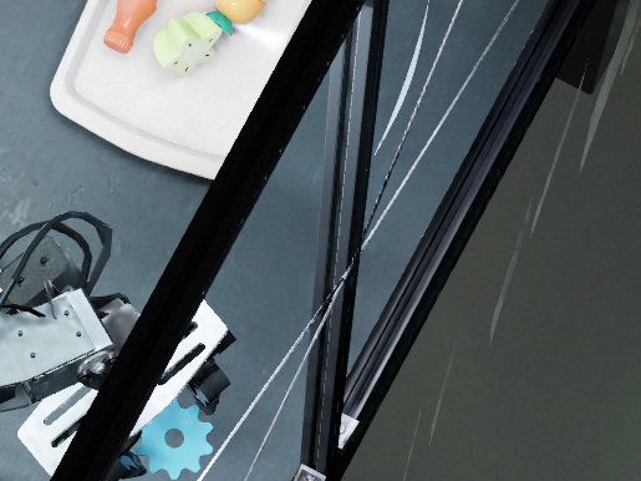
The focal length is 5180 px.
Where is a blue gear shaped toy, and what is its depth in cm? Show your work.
Position in the image: (187, 426)
Edges: (148, 469), (202, 422)
Size in pixels = sqrt((202 - 148)^2 + (469 - 422)^2) = 72 px
Real size: about 4.8 cm
Depth = focal length * real size / size in pixels = 5180 * 4.8 / 72 = 345.3 cm
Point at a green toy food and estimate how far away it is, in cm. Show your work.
Position in the image: (197, 35)
Edges: (158, 59), (214, 21)
Size in pixels = sqrt((214 - 158)^2 + (59 - 21)^2) = 68 px
Real size: about 4.7 cm
Depth = focal length * real size / size in pixels = 5180 * 4.7 / 68 = 358.0 cm
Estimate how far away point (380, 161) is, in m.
3.625
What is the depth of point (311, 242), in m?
3.613
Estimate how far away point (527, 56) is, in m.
3.621
